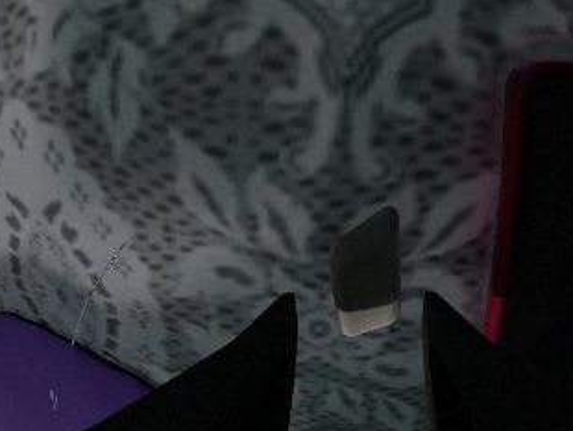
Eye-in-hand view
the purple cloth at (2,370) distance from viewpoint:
18.5cm
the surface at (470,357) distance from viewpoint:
6.7cm
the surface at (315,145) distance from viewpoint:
10.7cm
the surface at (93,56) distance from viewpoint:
10.4cm
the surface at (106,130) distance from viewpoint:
11.4cm
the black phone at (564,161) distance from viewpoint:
8.7cm
